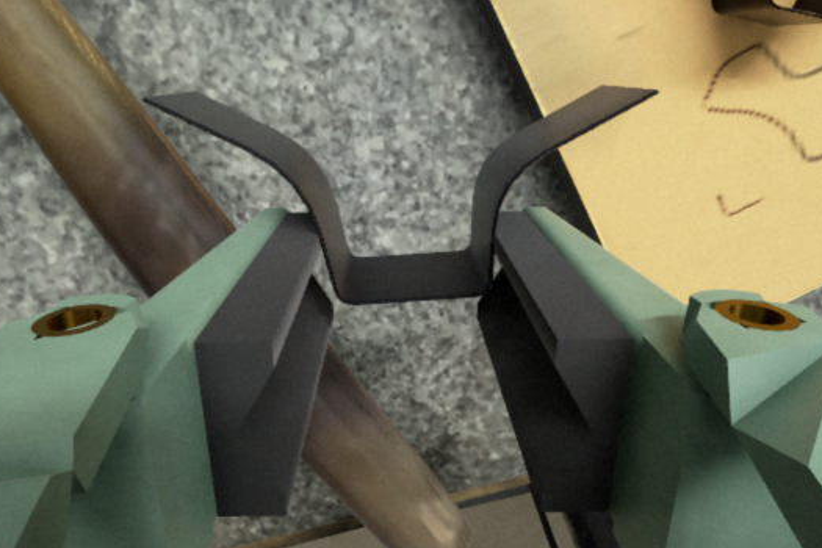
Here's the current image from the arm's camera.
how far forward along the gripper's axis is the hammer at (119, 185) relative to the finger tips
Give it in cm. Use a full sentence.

To be level with the hammer at (119, 185), the gripper must still advance 5.3 centimeters.

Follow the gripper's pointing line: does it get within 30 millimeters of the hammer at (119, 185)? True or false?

false

